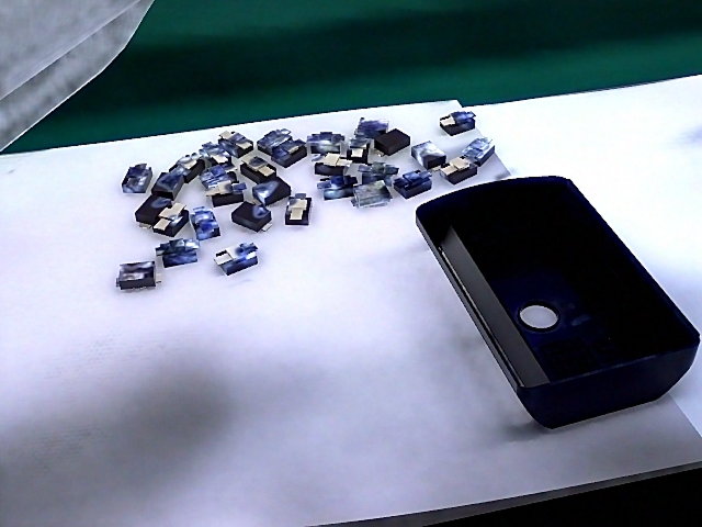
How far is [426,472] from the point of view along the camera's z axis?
22.71 inches

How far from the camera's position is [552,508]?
1.43 meters

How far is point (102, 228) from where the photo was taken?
76.5cm

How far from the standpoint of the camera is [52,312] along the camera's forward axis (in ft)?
2.27

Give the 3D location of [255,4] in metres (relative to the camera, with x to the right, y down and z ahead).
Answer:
(-0.112, -0.301, 1.097)

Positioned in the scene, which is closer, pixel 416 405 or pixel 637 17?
pixel 416 405

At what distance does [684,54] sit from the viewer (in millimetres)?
985

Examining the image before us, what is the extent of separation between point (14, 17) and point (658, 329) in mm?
484

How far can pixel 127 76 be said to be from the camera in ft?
3.22

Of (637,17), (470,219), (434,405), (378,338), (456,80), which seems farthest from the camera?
(637,17)

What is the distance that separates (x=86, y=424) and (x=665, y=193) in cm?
49.3

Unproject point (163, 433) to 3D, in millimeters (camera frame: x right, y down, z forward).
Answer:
(-120, 109, 605)

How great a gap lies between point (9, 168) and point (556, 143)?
487mm

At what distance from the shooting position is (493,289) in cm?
64.6

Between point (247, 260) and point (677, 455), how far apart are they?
0.34 metres

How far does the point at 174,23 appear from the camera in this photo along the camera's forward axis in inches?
42.00

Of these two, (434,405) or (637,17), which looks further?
(637,17)
